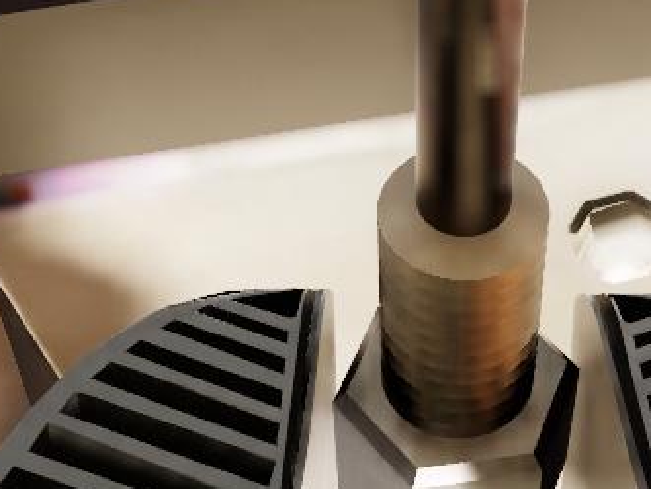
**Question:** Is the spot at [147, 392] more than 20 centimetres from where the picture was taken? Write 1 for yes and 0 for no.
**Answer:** 0

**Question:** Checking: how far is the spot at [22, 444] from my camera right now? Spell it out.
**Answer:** nine centimetres

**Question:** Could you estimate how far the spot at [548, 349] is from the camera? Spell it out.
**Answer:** eleven centimetres

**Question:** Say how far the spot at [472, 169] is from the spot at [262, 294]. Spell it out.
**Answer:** two centimetres

